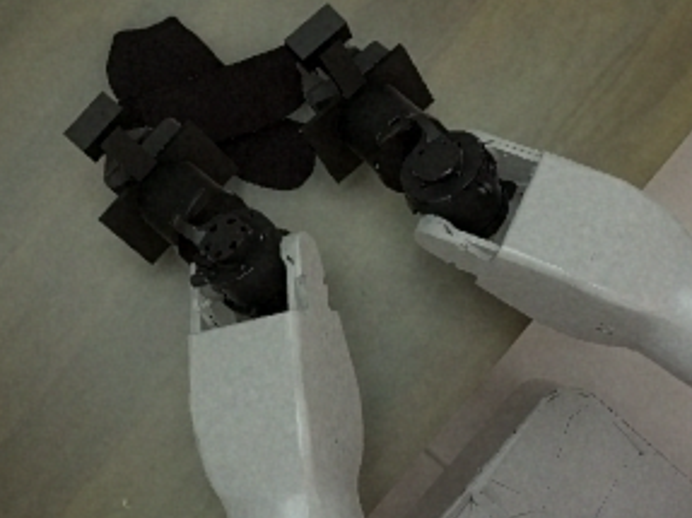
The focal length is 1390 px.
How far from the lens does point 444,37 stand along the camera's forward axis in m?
1.197

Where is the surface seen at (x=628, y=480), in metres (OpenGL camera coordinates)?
(0.346, -0.272, -1.685)

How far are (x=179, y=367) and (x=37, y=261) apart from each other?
14.9 cm

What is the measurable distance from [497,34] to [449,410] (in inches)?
12.86

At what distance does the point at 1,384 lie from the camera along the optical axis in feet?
3.833

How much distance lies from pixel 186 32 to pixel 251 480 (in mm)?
432

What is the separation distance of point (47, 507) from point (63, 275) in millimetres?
196

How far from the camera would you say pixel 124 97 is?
117.5 centimetres

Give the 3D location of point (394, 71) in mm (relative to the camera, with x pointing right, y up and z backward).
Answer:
(37, 143, -1063)

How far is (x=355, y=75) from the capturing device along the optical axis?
40.42 inches

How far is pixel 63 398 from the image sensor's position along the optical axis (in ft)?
3.842

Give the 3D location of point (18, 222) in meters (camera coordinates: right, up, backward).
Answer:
(-0.276, 0.030, -1.173)

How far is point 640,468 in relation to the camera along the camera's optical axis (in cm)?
168.6

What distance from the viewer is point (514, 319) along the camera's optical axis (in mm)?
1194

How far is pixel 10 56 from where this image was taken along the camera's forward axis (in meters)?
1.176

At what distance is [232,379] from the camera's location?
0.935 meters
